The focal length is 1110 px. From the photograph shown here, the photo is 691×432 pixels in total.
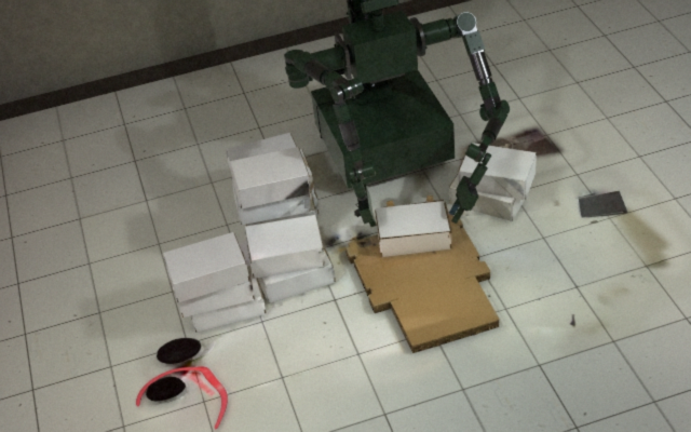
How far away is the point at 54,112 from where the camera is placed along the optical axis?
5.599 meters

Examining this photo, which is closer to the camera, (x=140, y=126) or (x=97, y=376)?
(x=97, y=376)

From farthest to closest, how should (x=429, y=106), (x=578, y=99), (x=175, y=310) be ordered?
(x=578, y=99) → (x=429, y=106) → (x=175, y=310)

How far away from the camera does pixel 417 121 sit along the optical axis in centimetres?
488.7

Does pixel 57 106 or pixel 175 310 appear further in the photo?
pixel 57 106

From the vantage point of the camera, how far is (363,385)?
414.6 cm

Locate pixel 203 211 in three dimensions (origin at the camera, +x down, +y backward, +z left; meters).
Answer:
(-0.022, -4.947, 0.634)

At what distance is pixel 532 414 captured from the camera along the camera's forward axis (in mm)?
3980

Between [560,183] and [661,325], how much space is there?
89.3 cm

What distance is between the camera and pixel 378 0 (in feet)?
14.608

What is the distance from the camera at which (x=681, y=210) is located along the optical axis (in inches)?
184.23

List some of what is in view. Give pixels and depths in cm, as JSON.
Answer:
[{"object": "red ribbon", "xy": [213, 381], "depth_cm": 420.2}]

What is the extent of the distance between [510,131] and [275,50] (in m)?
1.396

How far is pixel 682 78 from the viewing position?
534.4cm

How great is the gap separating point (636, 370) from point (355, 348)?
105.2cm

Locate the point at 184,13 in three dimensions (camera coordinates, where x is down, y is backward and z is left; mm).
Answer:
(-1011, -5535, 806)

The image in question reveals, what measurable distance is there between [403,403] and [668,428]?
94.1cm

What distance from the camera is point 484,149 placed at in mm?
4434
